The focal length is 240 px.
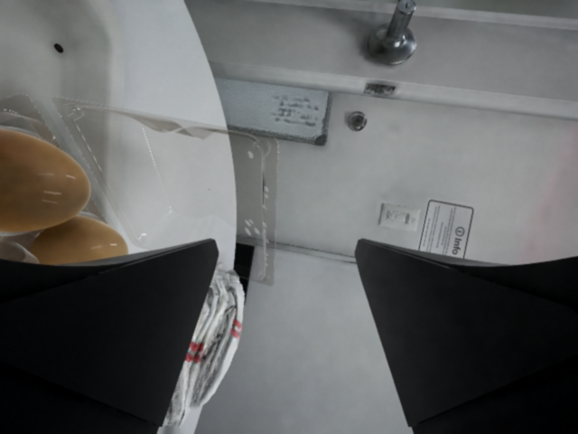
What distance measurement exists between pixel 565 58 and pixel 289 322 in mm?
888

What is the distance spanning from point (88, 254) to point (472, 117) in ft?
3.16

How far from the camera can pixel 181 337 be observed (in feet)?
0.29

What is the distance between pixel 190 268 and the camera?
0.301 feet

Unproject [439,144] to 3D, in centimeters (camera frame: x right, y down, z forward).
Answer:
(46.7, -22.6, 75.1)

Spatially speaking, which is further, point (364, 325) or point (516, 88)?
point (364, 325)

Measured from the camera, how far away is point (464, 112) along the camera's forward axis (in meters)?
0.74

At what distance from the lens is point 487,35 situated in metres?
0.45

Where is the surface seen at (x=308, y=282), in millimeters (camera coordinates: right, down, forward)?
(64, 215, 795)

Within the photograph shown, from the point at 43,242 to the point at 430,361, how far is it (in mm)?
170

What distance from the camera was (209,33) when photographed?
493mm

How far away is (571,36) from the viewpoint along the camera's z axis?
44.0 cm

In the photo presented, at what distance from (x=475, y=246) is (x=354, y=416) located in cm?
67.1

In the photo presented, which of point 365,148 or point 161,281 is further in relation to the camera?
point 365,148

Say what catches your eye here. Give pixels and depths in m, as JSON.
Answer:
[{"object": "towel", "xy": [231, 332], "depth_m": 0.380}]

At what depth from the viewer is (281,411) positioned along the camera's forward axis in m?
0.82

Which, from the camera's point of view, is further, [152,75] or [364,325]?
[364,325]

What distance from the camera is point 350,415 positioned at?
794 millimetres
